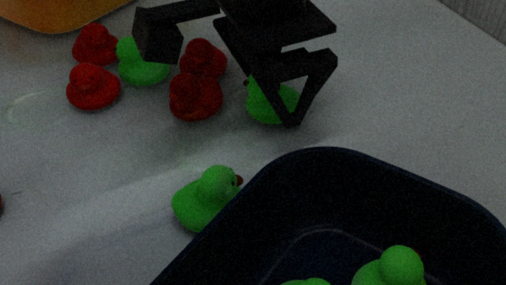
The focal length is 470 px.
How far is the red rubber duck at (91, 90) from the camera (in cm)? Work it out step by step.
True size ≈ 4.2 cm
Endpoints: (87, 110), (98, 66)
Size in pixels = √((98 − 87)² + (110 − 66)²) = 45 px
Distance from the camera = focal length × true size ÷ size in pixels = 470 × 4.2 ÷ 45 = 43.9 cm
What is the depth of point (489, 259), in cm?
27.9
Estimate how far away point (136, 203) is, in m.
0.369
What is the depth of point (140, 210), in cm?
36.4
